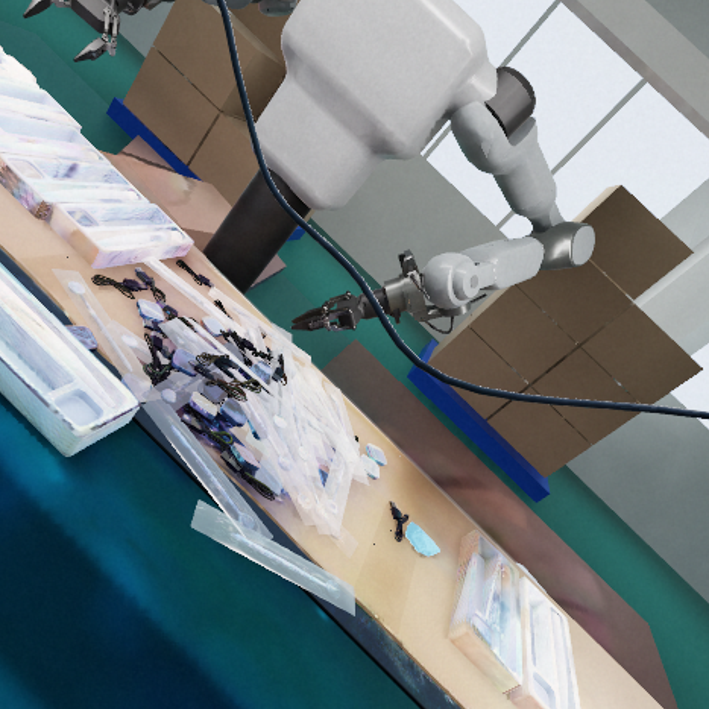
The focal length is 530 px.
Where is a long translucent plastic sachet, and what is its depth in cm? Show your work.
Location: (199, 460)
Opposite edges: (165, 418), (257, 535)
Apparent span = √((257 - 165)² + (535 - 418)²) = 149 px
Physical span ≈ 18.2 cm
Distance = focal length · physical span / apparent span = 530 · 18.2 / 149 = 64.7 cm
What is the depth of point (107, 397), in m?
0.61
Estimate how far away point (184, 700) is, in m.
0.46
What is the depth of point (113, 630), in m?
0.46
